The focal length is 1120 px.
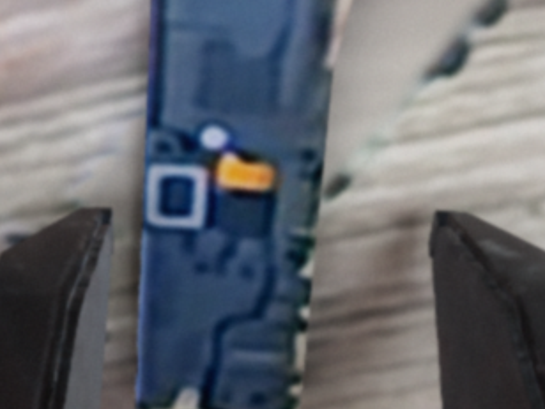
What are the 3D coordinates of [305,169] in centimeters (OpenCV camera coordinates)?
(0.4, -0.4, 12.4)

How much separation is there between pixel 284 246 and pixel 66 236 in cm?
3.0

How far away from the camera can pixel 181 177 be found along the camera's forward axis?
0.405 ft

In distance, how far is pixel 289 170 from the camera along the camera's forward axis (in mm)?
124

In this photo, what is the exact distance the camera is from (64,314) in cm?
9.0

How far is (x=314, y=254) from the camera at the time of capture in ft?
0.42

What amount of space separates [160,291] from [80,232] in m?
0.02

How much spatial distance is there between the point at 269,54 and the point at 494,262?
1.26 inches

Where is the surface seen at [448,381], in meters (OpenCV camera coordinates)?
(0.018, 0.018, 0.113)

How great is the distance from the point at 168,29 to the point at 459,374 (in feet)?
0.15

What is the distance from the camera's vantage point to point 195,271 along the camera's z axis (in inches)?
5.12

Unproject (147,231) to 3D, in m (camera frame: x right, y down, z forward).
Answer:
(-0.014, 0.003, 0.127)

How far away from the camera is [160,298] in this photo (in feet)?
0.43

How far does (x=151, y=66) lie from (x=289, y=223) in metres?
0.02

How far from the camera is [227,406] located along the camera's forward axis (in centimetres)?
14.1

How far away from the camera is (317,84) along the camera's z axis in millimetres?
118

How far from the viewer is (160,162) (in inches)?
4.81
